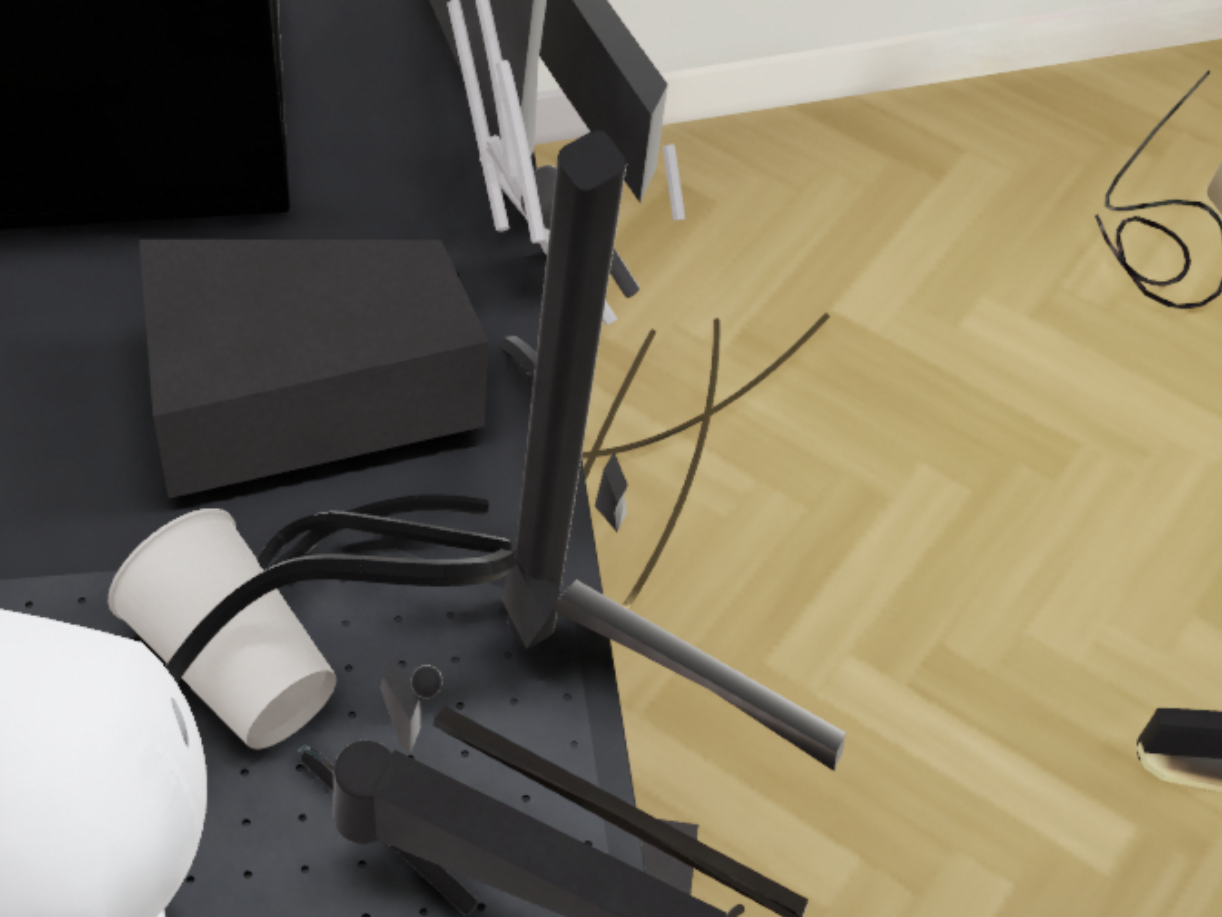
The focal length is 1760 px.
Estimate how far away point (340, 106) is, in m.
1.219
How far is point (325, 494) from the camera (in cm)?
105.3
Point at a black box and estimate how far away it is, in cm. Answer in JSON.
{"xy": [316, 393], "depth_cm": 99.2}
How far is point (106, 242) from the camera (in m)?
1.156
